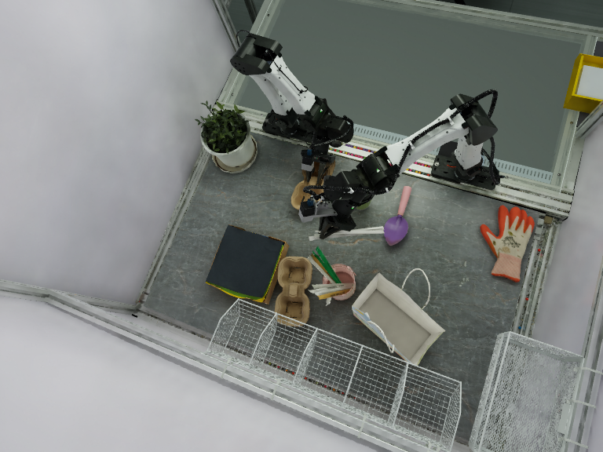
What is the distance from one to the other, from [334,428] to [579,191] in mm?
1004

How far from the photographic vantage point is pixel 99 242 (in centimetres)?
119.3

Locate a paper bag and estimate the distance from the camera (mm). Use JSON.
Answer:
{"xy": [384, 321], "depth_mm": 1261}

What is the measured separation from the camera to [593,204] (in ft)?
3.647

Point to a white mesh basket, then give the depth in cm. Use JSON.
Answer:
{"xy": [566, 423], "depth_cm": 79.7}

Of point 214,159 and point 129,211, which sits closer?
point 129,211

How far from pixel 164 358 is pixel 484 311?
0.899m

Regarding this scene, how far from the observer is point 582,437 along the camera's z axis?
77.4 centimetres

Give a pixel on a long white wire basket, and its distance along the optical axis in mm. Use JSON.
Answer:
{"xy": [429, 443], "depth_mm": 806}

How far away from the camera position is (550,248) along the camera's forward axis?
1.297 m

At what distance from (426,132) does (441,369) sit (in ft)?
2.278

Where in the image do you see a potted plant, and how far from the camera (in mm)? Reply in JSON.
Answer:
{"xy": [231, 132], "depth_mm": 1321}

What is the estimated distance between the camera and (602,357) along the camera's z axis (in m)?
0.804

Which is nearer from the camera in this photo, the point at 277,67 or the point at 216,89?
the point at 277,67

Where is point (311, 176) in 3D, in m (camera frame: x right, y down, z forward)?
(0.034, -0.171, 1.426)

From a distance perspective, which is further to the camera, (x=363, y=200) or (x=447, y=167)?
(x=447, y=167)

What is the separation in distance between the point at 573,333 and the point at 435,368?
375 millimetres

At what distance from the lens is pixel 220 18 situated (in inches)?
55.96

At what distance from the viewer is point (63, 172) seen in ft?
3.282

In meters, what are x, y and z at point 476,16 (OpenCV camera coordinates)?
(0.637, -0.765, 1.519)

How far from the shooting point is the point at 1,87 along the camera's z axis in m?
0.804
